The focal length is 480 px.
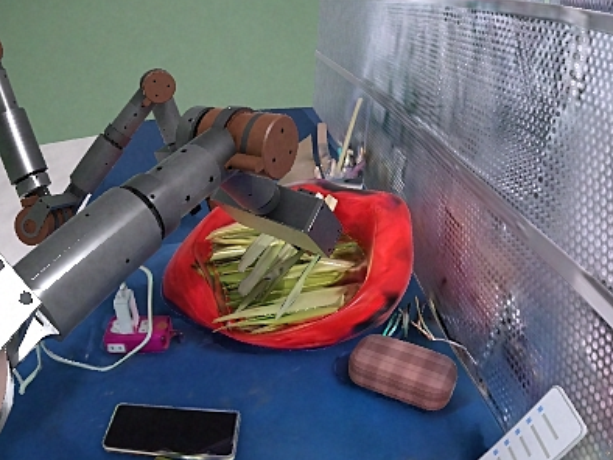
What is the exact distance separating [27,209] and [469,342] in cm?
71.9

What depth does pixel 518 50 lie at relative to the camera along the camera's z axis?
52.0 centimetres

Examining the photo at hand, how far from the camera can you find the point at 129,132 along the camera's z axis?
81.6 cm

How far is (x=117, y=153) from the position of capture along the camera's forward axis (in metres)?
0.81

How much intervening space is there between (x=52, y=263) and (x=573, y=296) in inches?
18.30

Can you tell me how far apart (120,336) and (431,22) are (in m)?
0.72

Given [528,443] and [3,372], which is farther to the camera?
[528,443]

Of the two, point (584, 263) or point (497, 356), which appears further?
point (497, 356)

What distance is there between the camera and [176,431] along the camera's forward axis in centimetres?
54.0

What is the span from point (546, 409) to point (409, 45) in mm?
713

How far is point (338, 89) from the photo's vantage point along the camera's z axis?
61.90 inches

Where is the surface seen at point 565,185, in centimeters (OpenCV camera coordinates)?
(27.0, -5.4, 45.7)

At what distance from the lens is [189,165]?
1.168 feet

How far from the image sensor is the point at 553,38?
46.0 centimetres

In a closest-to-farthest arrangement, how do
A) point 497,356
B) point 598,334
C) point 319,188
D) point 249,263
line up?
point 598,334, point 497,356, point 249,263, point 319,188

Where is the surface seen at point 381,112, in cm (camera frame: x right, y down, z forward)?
(17.6, -27.8, 110.8)

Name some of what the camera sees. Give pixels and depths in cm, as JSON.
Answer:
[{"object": "red plastic bag", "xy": [192, 266], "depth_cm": 73.7}]

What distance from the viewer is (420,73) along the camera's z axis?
841mm
